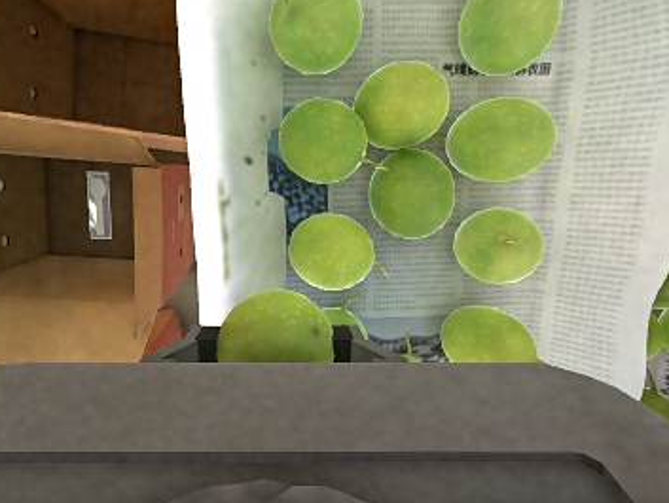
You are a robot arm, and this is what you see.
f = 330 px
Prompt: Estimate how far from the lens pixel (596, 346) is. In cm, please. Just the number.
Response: 29.5

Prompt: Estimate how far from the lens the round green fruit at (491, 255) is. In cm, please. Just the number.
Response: 23.3

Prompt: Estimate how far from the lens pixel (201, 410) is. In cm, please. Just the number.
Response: 8.4

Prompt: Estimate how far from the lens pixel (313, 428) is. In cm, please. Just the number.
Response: 8.4

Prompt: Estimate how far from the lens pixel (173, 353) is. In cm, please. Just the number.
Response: 12.4

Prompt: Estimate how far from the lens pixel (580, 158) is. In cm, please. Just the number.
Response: 27.4

